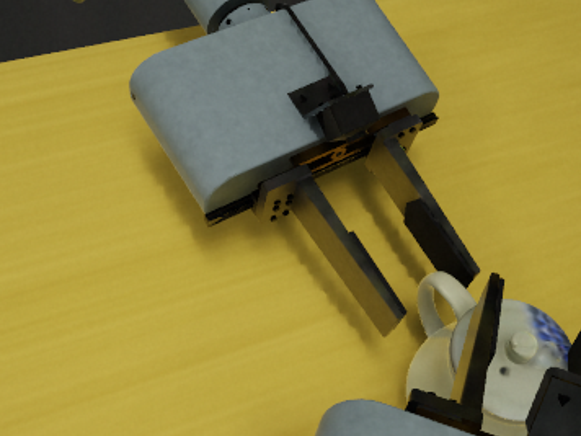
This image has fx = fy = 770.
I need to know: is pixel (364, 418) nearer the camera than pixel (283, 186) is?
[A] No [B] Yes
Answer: B
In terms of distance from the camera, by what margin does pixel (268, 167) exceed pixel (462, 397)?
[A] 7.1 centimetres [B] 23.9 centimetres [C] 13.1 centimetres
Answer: C
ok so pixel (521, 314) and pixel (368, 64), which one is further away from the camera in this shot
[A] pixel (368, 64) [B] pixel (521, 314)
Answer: A
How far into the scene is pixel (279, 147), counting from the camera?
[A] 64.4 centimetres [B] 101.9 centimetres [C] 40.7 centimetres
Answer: C
